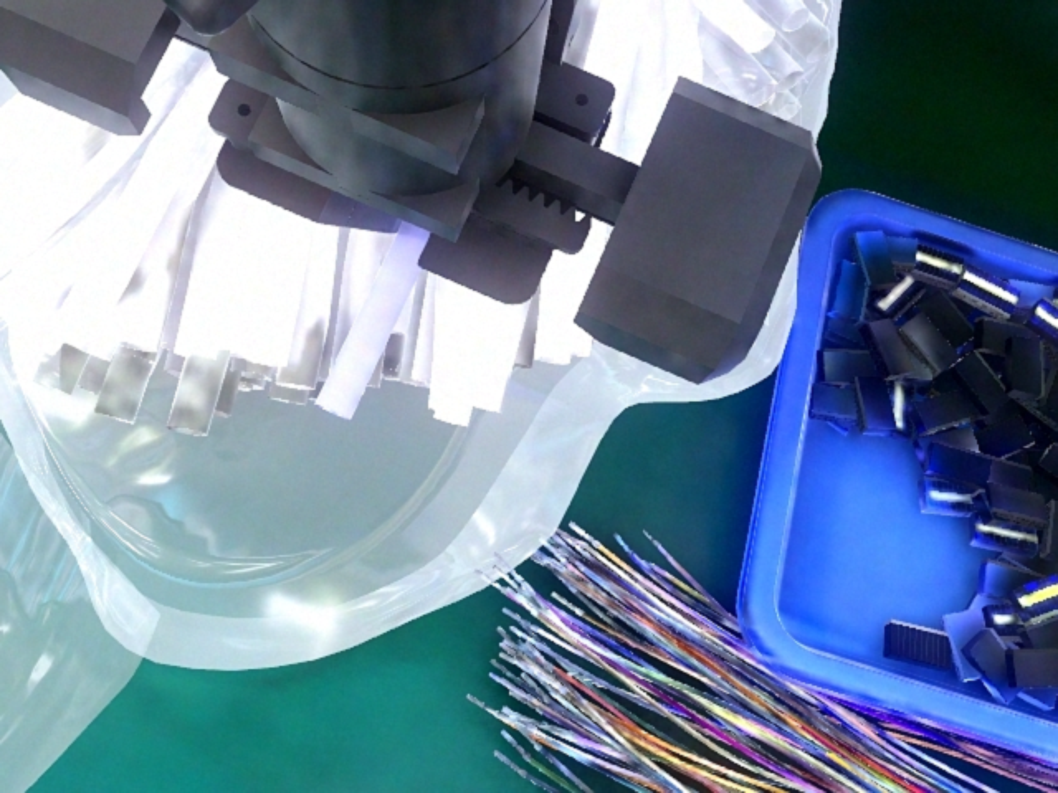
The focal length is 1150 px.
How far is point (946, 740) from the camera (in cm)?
36.1
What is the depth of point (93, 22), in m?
0.249
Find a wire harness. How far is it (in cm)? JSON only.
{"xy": [544, 607], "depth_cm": 32.0}
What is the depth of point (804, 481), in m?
0.401
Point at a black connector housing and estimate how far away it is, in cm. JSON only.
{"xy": [901, 347], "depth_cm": 41.3}
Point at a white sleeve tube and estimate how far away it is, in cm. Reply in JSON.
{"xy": [389, 289], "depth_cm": 33.8}
